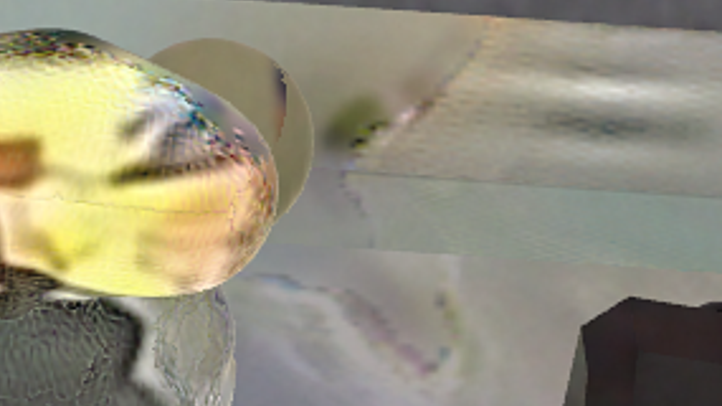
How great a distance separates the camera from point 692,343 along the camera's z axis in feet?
2.715

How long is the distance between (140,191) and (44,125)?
0.67 inches

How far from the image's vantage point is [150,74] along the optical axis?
2.959 feet

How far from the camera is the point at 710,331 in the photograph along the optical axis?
0.833m

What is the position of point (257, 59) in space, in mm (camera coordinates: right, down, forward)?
(-16, -22, 965)

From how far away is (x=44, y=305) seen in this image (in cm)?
91.0

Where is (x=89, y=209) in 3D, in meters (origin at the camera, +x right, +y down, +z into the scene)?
(-0.039, 0.001, 0.893)

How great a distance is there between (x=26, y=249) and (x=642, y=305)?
0.106 m

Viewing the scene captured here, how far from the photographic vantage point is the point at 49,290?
905mm

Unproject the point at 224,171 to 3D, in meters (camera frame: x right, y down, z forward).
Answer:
(-0.020, -0.005, 0.894)

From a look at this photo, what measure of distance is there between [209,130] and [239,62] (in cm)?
6.6

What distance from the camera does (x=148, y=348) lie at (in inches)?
36.12

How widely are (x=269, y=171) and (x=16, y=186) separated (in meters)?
0.038

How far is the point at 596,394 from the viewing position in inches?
32.41

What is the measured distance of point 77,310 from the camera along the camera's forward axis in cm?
91.4

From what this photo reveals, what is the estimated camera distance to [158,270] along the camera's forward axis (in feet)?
2.942
